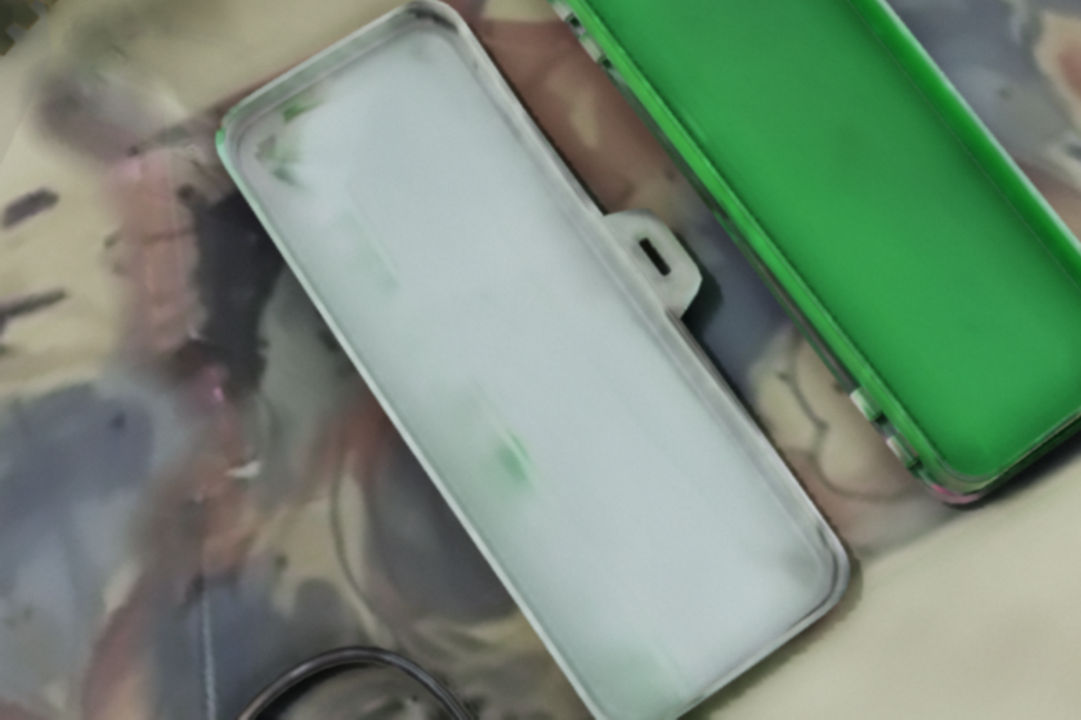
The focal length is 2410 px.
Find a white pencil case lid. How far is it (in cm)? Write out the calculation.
Pixel: (704, 581)
Edge pixels: (337, 41), (760, 660)
Apparent span = sqrt((760 - 337)^2 + (660 - 41)^2) = 750 px
Actual span ≈ 21.0 cm
Depth = focal length * actual span / apparent span = 2410 * 21.0 / 750 = 67.5 cm
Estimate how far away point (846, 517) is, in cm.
64.8
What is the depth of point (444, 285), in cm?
65.8
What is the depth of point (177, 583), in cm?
62.9
